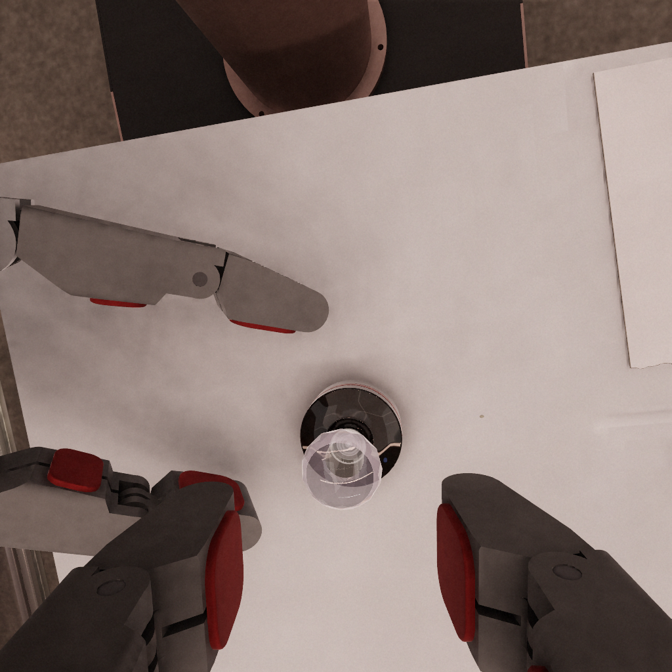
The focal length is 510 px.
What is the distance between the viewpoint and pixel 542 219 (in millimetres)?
256

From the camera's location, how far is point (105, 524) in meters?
0.214

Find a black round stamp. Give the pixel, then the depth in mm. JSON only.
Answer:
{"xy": [355, 451], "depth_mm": 210}

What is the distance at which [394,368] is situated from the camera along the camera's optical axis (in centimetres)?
27.5

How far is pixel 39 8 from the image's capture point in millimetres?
877

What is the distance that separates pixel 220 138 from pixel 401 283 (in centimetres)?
12.4

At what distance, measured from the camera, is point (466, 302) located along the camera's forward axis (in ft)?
0.874

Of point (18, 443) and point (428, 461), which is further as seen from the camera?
point (18, 443)

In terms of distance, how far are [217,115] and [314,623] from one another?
552 mm

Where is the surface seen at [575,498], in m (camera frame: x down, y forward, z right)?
(0.087, 0.272, 0.129)

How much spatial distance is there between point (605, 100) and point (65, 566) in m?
0.401

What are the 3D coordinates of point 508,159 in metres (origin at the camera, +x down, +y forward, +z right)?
(-0.089, 0.255, 0.087)

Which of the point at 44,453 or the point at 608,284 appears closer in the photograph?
the point at 44,453

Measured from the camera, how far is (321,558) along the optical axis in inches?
11.60

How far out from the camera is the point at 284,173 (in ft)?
0.883

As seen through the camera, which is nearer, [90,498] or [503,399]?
[90,498]

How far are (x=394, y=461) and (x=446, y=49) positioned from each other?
507mm

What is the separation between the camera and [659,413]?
0.262m
